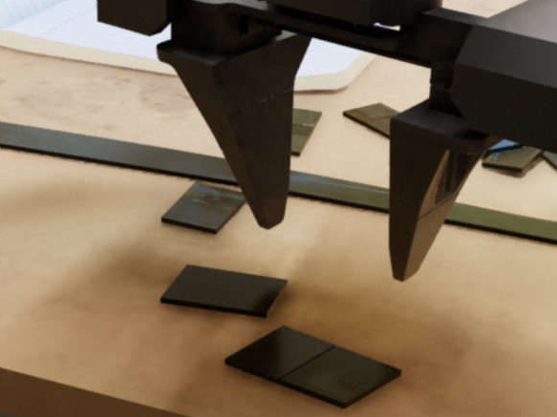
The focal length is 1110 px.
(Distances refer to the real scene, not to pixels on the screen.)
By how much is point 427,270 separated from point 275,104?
0.089m

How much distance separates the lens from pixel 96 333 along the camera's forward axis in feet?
1.250

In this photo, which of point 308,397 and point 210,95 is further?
point 210,95

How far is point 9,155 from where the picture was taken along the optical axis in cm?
50.9

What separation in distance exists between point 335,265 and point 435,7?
0.121 m

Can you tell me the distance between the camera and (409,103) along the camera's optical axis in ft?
1.930

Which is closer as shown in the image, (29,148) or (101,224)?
(101,224)

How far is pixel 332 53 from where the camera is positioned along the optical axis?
0.620 metres

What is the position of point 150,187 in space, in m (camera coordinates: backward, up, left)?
(-0.485, 0.009, 0.056)

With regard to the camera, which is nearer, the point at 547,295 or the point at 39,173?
the point at 547,295

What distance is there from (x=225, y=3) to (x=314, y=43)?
269mm

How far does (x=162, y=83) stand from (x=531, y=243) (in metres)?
0.236

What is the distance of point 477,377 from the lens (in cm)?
36.8

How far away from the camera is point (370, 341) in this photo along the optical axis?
0.384 meters

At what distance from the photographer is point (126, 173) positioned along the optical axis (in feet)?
1.631

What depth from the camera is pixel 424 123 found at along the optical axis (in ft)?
1.083

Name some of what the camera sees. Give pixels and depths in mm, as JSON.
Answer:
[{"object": "black rectangular tile", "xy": [273, 347], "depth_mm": 373}]

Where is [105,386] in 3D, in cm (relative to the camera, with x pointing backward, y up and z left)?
(-35.4, -5.7, 5.5)
